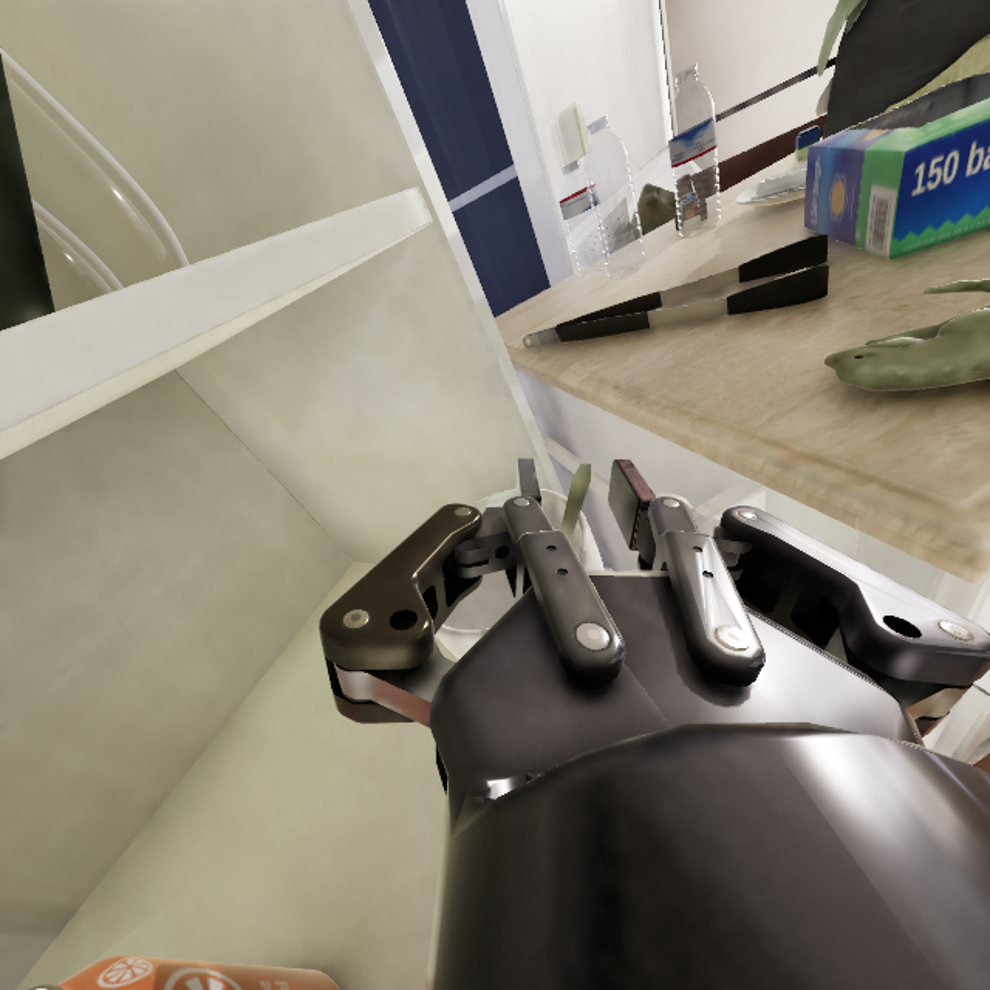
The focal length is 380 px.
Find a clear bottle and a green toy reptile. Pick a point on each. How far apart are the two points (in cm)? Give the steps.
Clear bottle: at (599, 160), depth ≈ 53.2 cm
Green toy reptile: at (888, 361), depth ≈ 20.3 cm
Difference across the image ≈ 39.8 cm
Depth difference = 53.2 - 20.3 = 32.9 cm
Distance = √(difference across the image² + depth difference²) = √(39.8² + 32.9²) = 51.6 cm
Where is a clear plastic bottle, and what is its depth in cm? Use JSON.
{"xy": [701, 215], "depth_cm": 61.0}
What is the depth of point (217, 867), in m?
0.241
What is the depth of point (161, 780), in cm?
29.4
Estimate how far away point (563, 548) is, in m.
0.095
